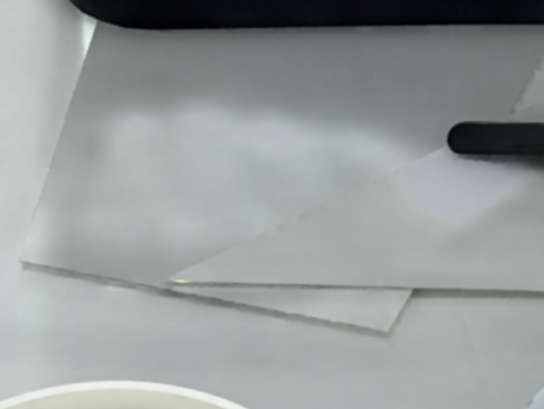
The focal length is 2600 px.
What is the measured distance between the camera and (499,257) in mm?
485

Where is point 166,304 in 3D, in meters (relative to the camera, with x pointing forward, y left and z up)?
(0.485, 0.020, -0.019)

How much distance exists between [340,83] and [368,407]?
0.088 m

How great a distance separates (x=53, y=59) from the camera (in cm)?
54.0

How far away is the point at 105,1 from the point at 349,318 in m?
0.102

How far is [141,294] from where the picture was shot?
0.487 m

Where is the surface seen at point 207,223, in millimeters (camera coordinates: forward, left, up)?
(498, 12, -4)

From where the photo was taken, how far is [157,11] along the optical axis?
53.9 cm

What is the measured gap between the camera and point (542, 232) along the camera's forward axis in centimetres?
49.0

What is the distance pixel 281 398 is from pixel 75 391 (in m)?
0.158

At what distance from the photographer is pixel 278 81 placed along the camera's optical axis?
1.735 ft

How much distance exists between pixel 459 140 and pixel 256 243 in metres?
0.046

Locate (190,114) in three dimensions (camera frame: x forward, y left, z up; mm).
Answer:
(523, 16, 18)

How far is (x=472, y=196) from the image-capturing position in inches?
19.62

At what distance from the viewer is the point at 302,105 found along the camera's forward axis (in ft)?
1.715

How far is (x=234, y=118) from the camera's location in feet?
1.709
